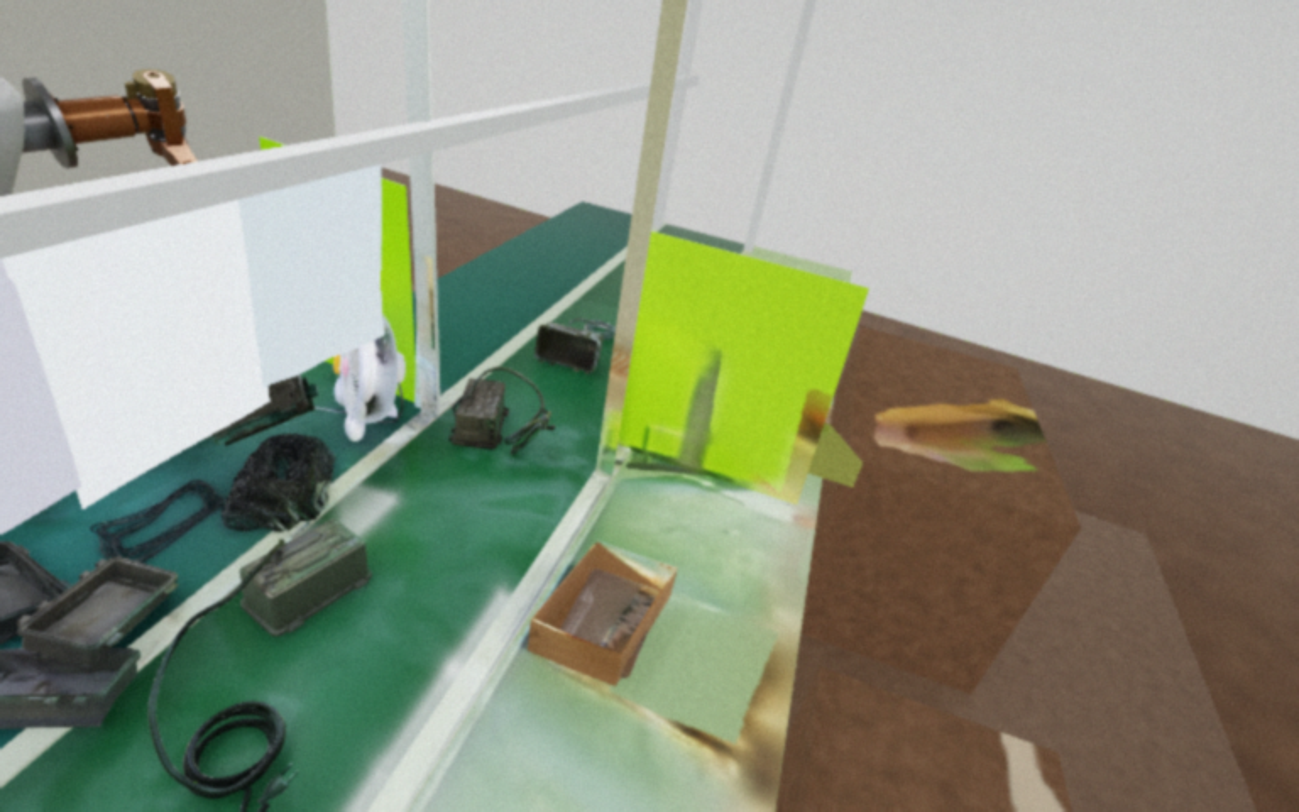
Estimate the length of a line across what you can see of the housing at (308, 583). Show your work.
Actual span ≈ 12.0 cm
Opposite edges: (283, 544), (324, 608)
Span in pixels = √((324 - 283)² + (608 - 544)²) = 76 px
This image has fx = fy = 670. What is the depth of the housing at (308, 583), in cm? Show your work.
Distance from the camera = focal length × actual span / span in pixels = 670 × 12.0 / 76 = 105.8 cm
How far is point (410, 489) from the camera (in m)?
1.348
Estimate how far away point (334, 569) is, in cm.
106.8
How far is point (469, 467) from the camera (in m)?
1.437
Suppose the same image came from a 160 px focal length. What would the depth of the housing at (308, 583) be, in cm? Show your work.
Distance from the camera = focal length × actual span / span in pixels = 160 × 12.0 / 76 = 25.3 cm
